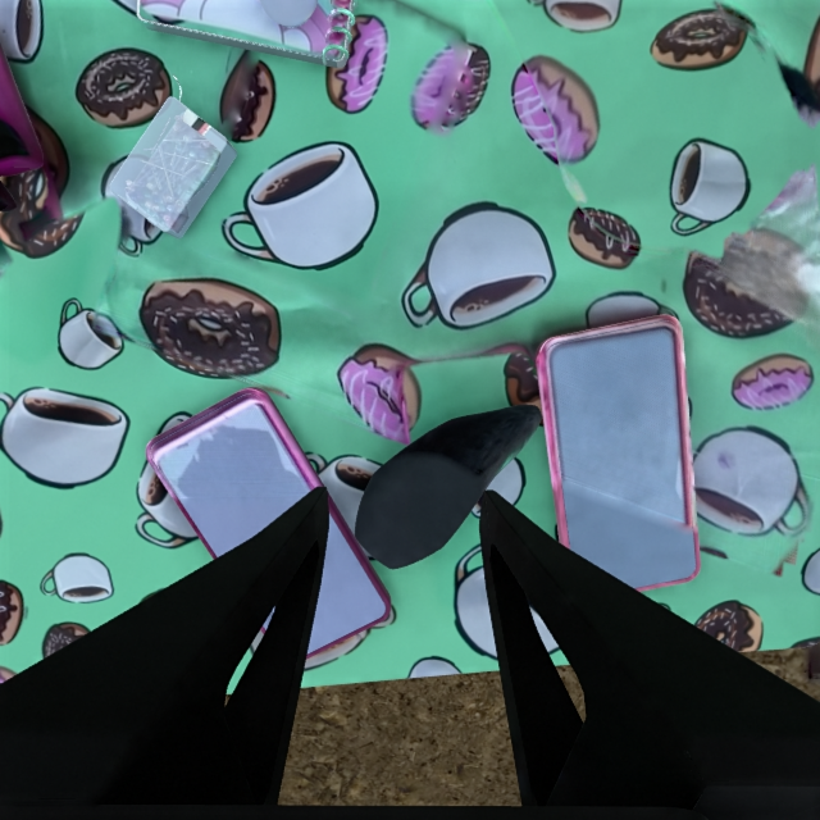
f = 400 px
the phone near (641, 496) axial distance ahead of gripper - 9.8 cm
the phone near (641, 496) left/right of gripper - right
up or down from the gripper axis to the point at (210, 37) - up
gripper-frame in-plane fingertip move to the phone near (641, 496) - right by 14.1 cm, down by 8.0 cm
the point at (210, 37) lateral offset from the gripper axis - left by 10.0 cm
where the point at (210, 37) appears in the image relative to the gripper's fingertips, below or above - above
